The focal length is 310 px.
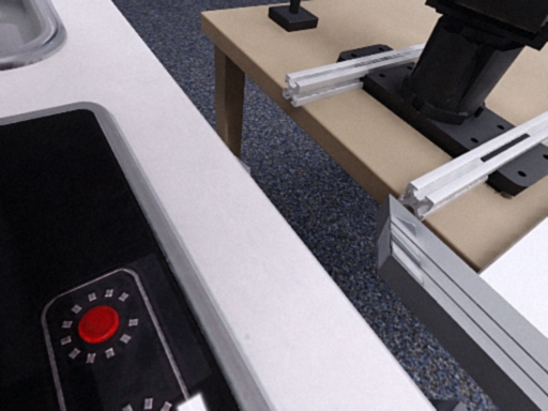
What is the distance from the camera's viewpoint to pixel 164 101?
0.178 metres

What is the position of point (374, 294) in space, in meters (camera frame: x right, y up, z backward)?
(0.226, -0.202, -0.702)

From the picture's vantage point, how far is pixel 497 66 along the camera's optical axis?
22.0 cm

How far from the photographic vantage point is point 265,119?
1.059 meters

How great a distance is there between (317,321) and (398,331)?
64.1cm

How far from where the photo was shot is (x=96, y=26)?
223mm

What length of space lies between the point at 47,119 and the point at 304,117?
0.185 metres

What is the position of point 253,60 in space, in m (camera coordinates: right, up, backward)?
(-0.021, 0.143, -0.307)

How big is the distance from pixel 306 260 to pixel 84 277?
80 mm

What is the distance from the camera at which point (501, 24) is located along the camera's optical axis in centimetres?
20.5

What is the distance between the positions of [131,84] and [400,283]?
0.189 metres

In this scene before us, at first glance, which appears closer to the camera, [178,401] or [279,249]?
[178,401]

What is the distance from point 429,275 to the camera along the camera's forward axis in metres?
0.153

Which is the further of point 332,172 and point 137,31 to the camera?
point 137,31

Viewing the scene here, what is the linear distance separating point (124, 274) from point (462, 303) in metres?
0.147

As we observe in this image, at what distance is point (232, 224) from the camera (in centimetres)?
13.1

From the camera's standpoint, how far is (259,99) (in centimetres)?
113.1

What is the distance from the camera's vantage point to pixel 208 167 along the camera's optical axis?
0.150 metres

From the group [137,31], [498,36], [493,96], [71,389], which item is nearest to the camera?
[71,389]

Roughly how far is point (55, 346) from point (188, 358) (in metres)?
0.039

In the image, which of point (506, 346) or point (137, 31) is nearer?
point (506, 346)

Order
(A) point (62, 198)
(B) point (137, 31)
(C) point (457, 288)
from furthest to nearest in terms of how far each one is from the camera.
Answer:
(B) point (137, 31), (C) point (457, 288), (A) point (62, 198)

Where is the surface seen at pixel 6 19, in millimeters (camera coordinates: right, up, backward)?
(-277, 193, -322)
